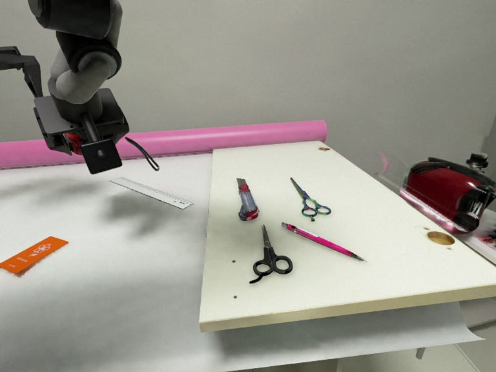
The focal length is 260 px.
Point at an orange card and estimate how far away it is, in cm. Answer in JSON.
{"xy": [26, 259], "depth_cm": 42.9}
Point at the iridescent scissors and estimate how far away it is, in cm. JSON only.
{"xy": [305, 196], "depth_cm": 54.1}
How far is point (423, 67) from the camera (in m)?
1.187
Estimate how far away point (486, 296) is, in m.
0.321
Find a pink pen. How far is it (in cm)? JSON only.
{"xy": [319, 239], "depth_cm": 40.0}
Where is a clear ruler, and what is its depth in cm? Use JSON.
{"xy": [146, 192], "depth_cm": 65.0}
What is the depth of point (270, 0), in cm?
102.8
